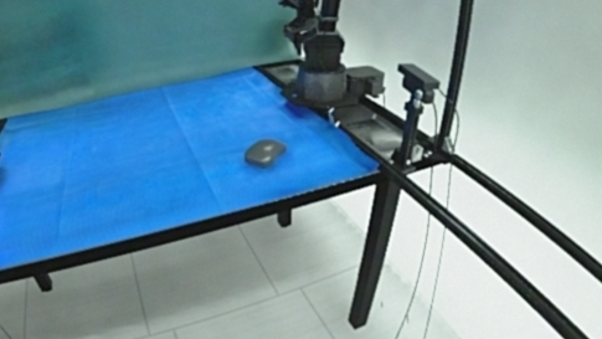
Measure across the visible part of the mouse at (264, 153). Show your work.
Real size: about 8.5 cm
Edges: (244, 153), (284, 153)
Apparent size = 284 - 244 = 40 px
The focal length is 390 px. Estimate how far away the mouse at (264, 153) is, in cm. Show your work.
Depth = focal length * real size / apparent size = 390 * 8.5 / 40 = 82.9 cm
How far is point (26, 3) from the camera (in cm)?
90.6
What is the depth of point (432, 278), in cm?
127.1
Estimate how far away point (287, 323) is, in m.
1.292
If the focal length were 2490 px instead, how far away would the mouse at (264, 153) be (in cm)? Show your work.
Depth = focal length * real size / apparent size = 2490 * 8.5 / 40 = 529.1 cm
